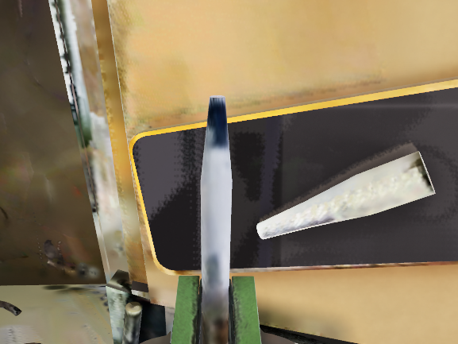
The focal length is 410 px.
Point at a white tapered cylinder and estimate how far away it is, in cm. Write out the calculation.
Location: (367, 194)
Edges: (258, 235), (427, 171)
Apparent span = √((427 - 258)² + (235 - 171)²) = 181 px
Physical span ≈ 7.5 cm
Depth = focal length · physical span / apparent span = 410 · 7.5 / 181 = 17.0 cm
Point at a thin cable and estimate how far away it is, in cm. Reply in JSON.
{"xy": [6, 305], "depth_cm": 39.0}
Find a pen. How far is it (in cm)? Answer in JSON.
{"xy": [211, 247], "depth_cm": 12.4}
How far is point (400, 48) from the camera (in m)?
0.165
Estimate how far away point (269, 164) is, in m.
0.188
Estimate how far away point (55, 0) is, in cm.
20.3
